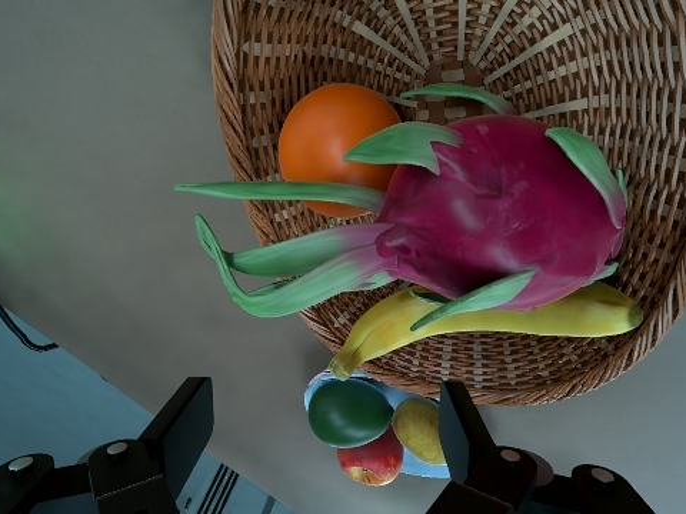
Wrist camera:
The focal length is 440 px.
camera to the pink dragon fruit @ [505, 187] distance pls
About 180 mm from the camera.
What distance is the green avocado @ [360, 413] from the camera at?
I'd estimate 423 mm.
What's the range from the camera to the spot at [223, 430]?
Its depth is about 703 mm.
What distance is there between the pink dragon fruit @ [505, 187] and the green avocado @ [360, 413]?
Just about 304 mm.
How far is the spot at [105, 343] from where the picture was taken?
Somewhere near 621 mm.
Camera distance of the spot at [669, 86]?
191 mm, roughly.
